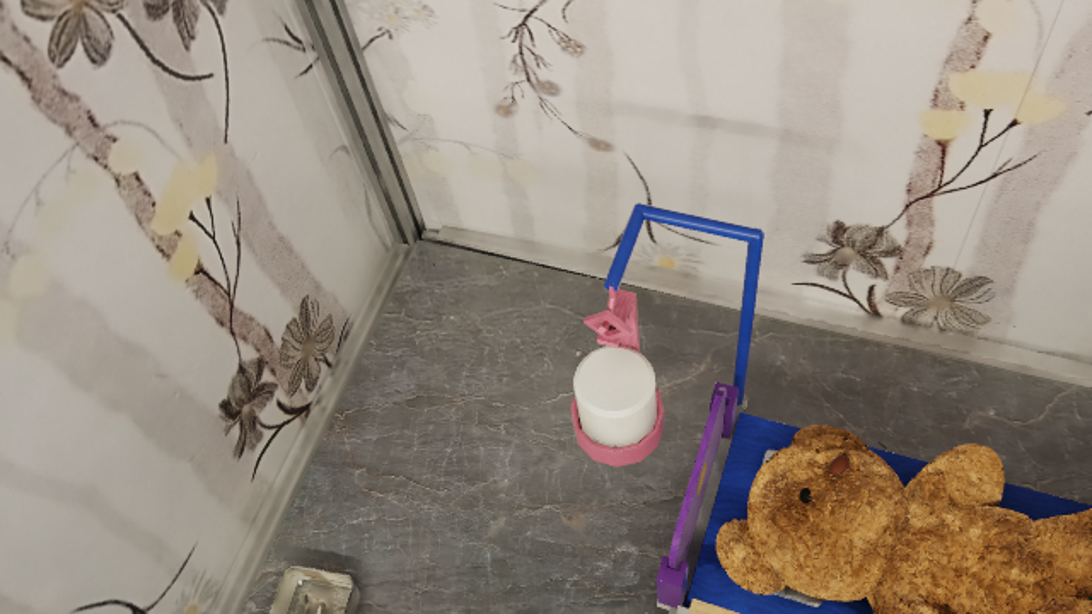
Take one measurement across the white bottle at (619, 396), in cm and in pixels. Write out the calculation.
True span ≈ 6.1 cm
Edges: (576, 399), (655, 394)
Apparent span = √((655 − 576)² + (399 − 394)²) = 79 px
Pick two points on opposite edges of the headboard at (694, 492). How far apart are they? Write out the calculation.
True span ≈ 15.3 cm
Edges: (673, 567), (725, 389)
Apparent span = √((725 − 673)² + (567 − 389)²) = 185 px
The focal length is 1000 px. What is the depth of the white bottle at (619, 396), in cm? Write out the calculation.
Distance from the camera = focal length × true span ÷ apparent span = 1000 × 6.1 ÷ 79 = 77.2 cm
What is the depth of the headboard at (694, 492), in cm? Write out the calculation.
Distance from the camera = focal length × true span ÷ apparent span = 1000 × 15.3 ÷ 185 = 82.7 cm
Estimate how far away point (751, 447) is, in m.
0.88
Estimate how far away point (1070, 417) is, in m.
0.97
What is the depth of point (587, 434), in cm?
82.7
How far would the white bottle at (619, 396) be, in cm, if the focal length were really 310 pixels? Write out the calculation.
Distance from the camera = focal length × true span ÷ apparent span = 310 × 6.1 ÷ 79 = 23.9 cm
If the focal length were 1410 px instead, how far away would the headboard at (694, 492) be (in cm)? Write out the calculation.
Distance from the camera = focal length × true span ÷ apparent span = 1410 × 15.3 ÷ 185 = 116.6 cm
